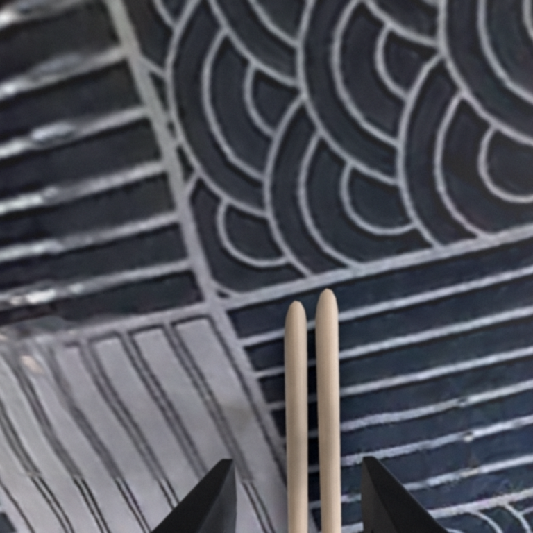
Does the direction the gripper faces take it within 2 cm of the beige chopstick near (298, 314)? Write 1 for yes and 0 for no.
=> 0
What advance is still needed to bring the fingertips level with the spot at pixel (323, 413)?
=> 0.8 cm
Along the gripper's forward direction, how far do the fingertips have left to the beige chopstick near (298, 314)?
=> 0.8 cm
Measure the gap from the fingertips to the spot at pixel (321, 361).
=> 2.8 cm
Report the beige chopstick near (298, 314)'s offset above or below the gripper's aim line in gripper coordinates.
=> 3.7 cm up
